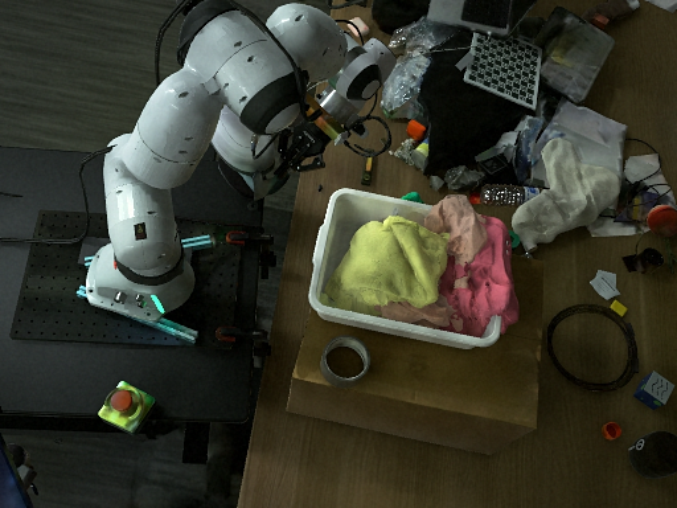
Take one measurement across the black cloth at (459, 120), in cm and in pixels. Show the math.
Real span: about 25.8 cm
Opposite edges: (425, 72), (482, 152)
Span in pixels = sqrt((482 - 425)^2 + (152 - 72)^2) = 98 px
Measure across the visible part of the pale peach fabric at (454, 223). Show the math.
Real span: about 12.3 cm
Opposite edges: (438, 203), (478, 252)
Span in pixels = sqrt((478 - 438)^2 + (252 - 203)^2) = 63 px
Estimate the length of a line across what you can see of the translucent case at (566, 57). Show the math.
Real span: about 20.5 cm
Opposite edges: (533, 39), (597, 75)
Span in pixels = sqrt((597 - 533)^2 + (75 - 39)^2) = 73 px
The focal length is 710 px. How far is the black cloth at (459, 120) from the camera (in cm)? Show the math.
Depth = focal length * real span / span in pixels = 710 * 25.8 / 98 = 186.9 cm
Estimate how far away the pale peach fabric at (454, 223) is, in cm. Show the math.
Depth = focal length * real span / span in pixels = 710 * 12.3 / 63 = 138.6 cm
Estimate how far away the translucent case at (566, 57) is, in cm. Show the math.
Depth = focal length * real span / span in pixels = 710 * 20.5 / 73 = 199.4 cm
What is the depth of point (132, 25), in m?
2.883
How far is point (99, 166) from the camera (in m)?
1.676
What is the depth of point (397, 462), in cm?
152.4
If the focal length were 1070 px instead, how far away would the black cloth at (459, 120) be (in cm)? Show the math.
Depth = focal length * real span / span in pixels = 1070 * 25.8 / 98 = 281.7 cm
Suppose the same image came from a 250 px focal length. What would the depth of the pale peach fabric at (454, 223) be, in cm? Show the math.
Depth = focal length * real span / span in pixels = 250 * 12.3 / 63 = 48.8 cm
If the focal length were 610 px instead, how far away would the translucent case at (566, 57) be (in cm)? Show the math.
Depth = focal length * real span / span in pixels = 610 * 20.5 / 73 = 171.3 cm
